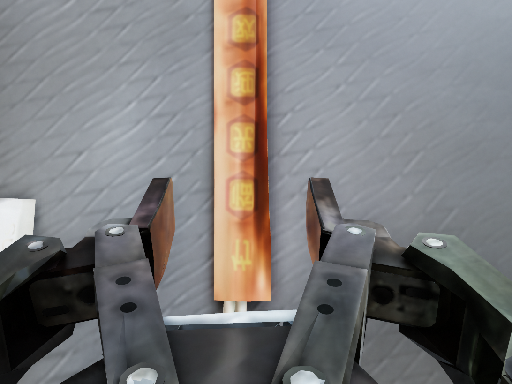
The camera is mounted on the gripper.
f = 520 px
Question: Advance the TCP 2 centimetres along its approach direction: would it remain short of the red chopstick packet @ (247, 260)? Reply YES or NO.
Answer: YES

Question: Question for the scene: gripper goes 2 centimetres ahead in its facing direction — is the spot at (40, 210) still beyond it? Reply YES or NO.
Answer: YES

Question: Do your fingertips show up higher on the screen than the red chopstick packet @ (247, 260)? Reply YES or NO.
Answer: YES.

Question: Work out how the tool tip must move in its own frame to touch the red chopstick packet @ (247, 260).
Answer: In the gripper's frame, the offset from the fingertips to the red chopstick packet @ (247, 260) is 0.1 centimetres to the right, 4.6 centimetres down and 3.2 centimetres forward.

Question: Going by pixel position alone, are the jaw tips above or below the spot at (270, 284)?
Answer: The jaw tips appear above the spot at (270, 284) in the image.

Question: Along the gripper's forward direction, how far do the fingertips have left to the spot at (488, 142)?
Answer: Around 6.7 centimetres to go.

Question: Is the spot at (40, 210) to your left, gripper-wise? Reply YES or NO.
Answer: YES

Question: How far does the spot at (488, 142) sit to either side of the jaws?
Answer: 11.5 centimetres to the right to line up with the spot at (488, 142).

